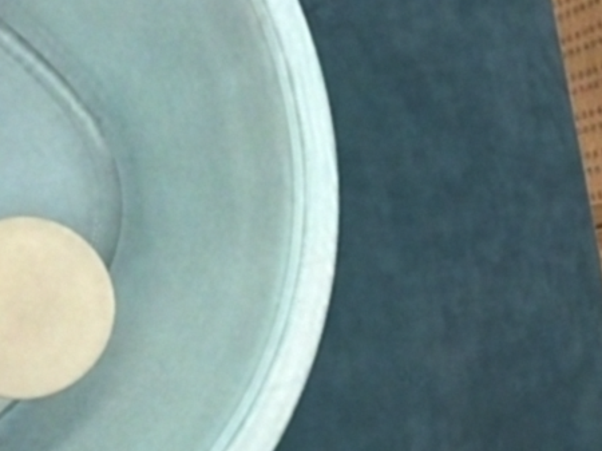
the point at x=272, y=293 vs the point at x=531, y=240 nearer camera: point at x=272, y=293
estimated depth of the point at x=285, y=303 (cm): 18.9
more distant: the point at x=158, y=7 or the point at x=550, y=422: point at x=550, y=422
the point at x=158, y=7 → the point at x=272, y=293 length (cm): 10.5
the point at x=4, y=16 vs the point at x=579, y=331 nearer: point at x=4, y=16
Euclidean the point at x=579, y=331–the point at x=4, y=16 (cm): 38.8
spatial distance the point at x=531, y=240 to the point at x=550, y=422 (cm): 11.3
